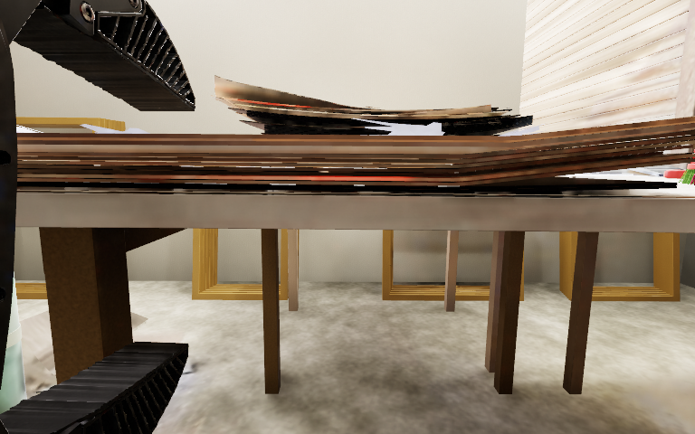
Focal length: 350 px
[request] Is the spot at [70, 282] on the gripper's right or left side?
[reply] Left, judging by the image.
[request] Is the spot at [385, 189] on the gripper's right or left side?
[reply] Right, judging by the image.
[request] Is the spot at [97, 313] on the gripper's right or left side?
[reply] Left, judging by the image.
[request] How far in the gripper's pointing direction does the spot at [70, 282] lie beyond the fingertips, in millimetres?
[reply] Approx. 148 mm.
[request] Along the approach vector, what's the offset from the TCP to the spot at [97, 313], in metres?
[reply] Roughly 0.155 m ahead of the tips.
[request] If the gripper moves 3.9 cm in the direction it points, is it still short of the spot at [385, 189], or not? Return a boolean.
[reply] false
